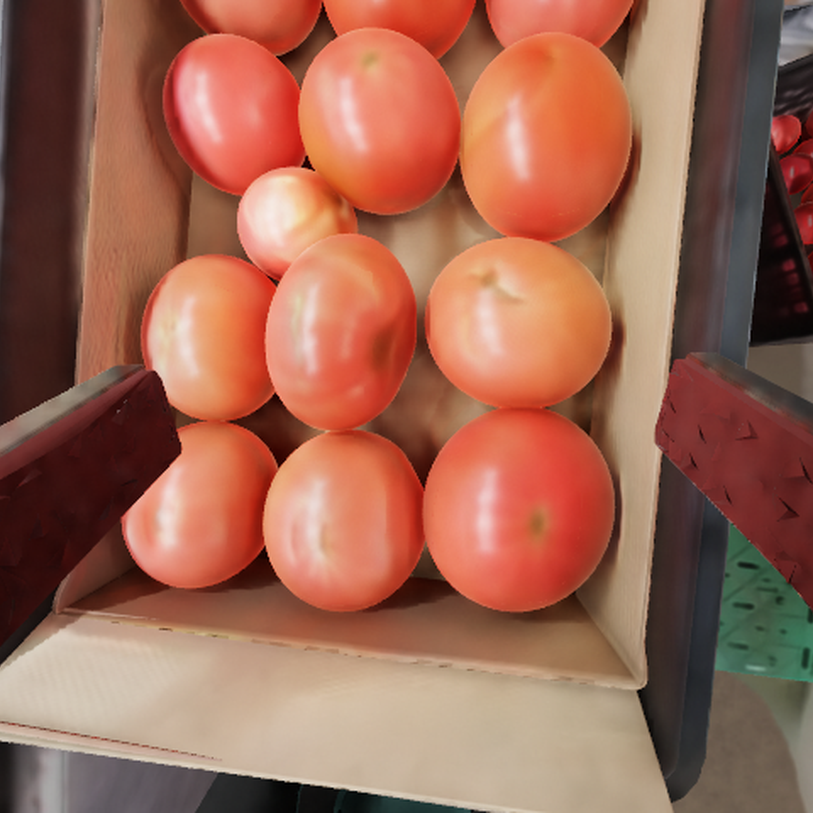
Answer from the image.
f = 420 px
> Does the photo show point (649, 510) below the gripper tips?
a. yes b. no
a.
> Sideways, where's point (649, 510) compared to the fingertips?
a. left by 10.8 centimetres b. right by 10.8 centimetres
b.
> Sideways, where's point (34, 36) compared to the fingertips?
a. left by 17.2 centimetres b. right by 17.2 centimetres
a.
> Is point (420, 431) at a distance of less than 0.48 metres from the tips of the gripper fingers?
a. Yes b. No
a.
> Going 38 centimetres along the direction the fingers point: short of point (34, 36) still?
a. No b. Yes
a.
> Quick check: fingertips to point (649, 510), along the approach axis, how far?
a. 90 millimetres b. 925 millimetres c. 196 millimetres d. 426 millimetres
a.
